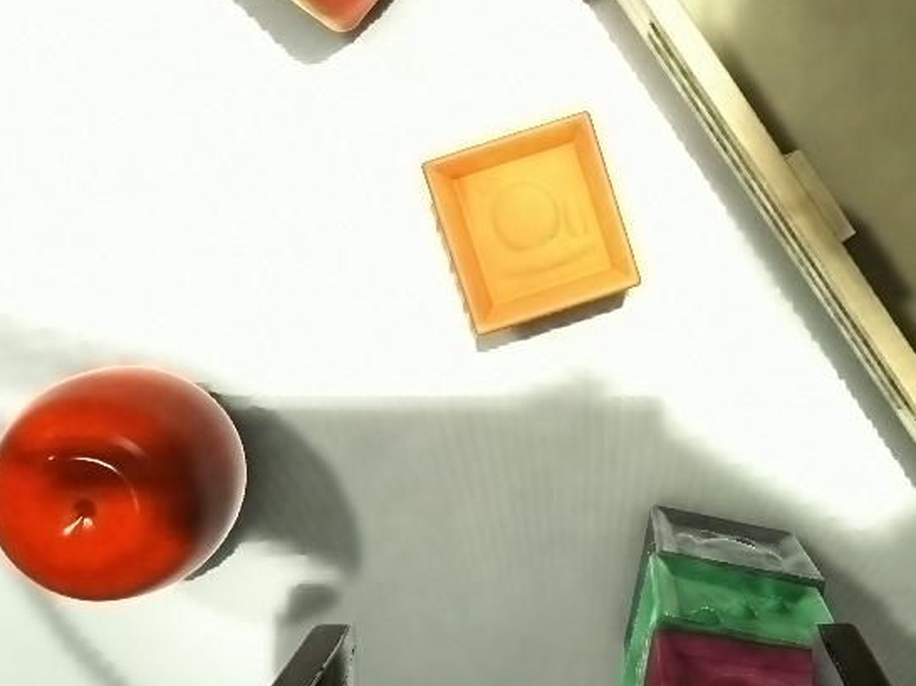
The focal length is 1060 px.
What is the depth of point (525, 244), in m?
0.322
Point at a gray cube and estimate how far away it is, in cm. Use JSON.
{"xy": [697, 537], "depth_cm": 36.8}
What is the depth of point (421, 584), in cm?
39.1
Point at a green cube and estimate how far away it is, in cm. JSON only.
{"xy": [797, 606], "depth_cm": 32.4}
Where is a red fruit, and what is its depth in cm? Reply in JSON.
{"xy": [116, 472], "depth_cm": 31.2}
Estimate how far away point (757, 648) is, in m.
0.276
